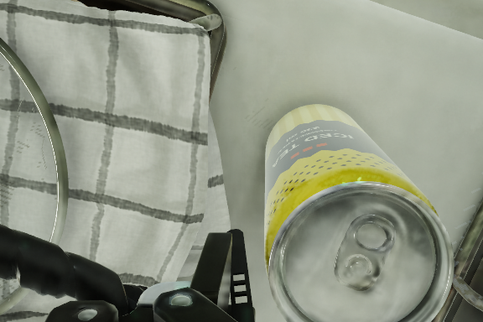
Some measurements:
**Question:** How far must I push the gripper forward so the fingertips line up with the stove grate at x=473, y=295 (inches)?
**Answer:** 3.8 in

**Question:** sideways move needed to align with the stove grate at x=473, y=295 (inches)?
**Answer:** right 3.3 in

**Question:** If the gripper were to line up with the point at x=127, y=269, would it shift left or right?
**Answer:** left

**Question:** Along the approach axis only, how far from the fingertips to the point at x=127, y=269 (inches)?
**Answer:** 2.4 in

